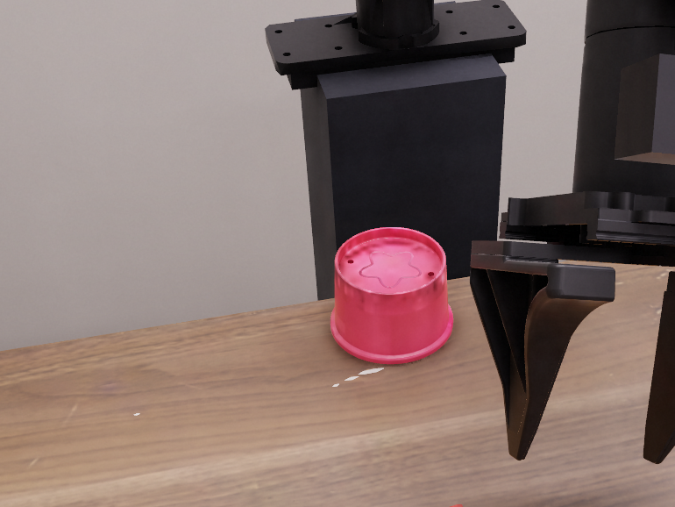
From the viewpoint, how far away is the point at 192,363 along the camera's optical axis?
565mm

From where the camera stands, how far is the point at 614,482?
482 mm

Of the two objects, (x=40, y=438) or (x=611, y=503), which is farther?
(x=40, y=438)

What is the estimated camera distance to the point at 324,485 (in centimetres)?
49.2

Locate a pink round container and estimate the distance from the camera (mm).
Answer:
(380, 263), 562 mm

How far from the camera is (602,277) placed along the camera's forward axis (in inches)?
12.43

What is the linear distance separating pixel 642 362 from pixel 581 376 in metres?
0.035

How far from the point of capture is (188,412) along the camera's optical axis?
535mm

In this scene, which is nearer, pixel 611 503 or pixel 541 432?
pixel 611 503

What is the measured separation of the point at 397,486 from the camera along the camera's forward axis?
48.9 centimetres

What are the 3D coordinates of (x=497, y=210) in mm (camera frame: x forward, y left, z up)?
(884, -135, 37)

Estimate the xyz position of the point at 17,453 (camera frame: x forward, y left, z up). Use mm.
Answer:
(520, 155, -97)

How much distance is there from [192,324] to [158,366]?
0.119 feet

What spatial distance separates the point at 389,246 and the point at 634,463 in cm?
17.5

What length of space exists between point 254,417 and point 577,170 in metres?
0.234

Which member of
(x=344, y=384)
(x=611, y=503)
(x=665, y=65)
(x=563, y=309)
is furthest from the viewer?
(x=344, y=384)

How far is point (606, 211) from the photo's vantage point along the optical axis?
0.322 m

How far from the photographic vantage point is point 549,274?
316 mm
